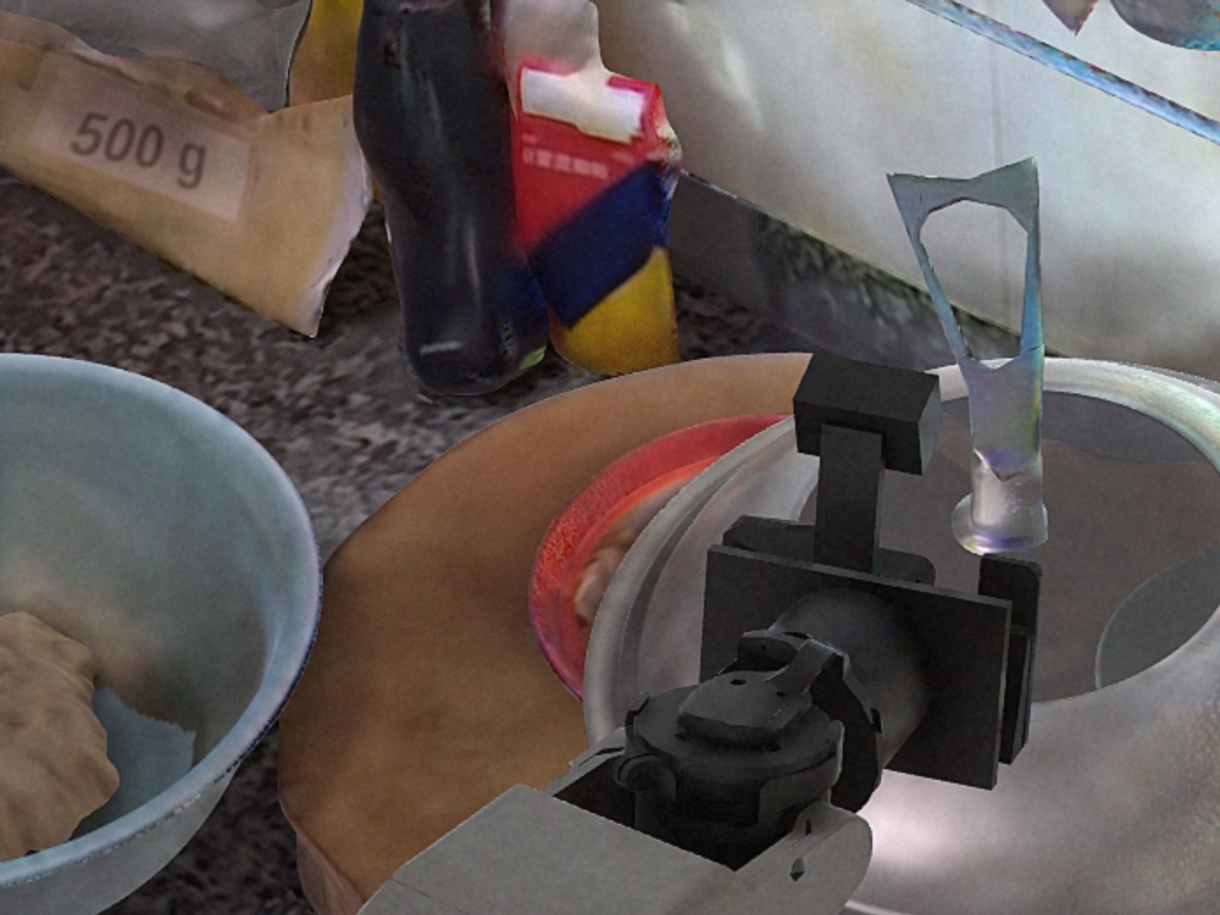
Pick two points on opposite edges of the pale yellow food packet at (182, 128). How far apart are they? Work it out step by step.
Physical span ≈ 8.1 cm
Endpoints: (135, 242), (209, 66)
Span in pixels = √((209 − 135)² + (242 − 66)²) = 191 px
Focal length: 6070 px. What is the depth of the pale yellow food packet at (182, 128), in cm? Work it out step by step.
Distance = focal length × physical span ÷ span in pixels = 6070 × 8.1 ÷ 191 = 257.4 cm
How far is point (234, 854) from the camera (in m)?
2.30
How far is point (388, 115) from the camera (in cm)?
242.7
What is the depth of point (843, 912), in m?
2.10
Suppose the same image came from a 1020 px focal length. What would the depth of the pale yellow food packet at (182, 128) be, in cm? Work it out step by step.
Distance = focal length × physical span ÷ span in pixels = 1020 × 8.1 ÷ 191 = 43.3 cm
